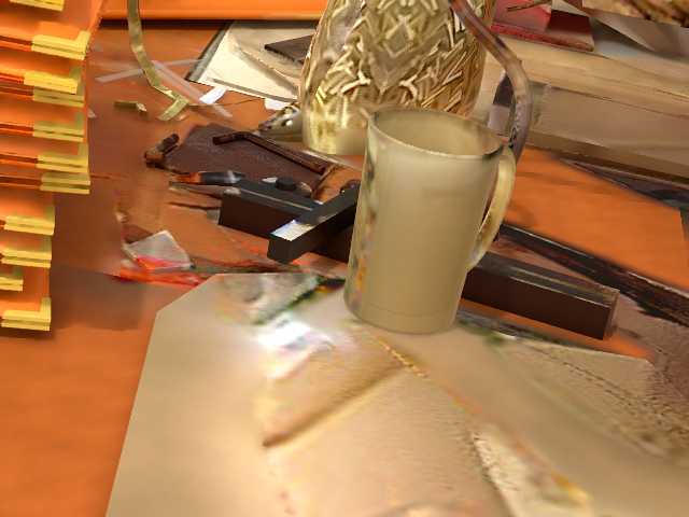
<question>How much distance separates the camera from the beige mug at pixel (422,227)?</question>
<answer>34.6 inches.</answer>
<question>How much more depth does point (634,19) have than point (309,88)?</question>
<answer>13.5 inches.</answer>
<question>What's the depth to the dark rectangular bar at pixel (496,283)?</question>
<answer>37.8 inches.</answer>
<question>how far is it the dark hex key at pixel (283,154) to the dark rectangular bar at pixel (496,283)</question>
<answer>8.2 inches.</answer>
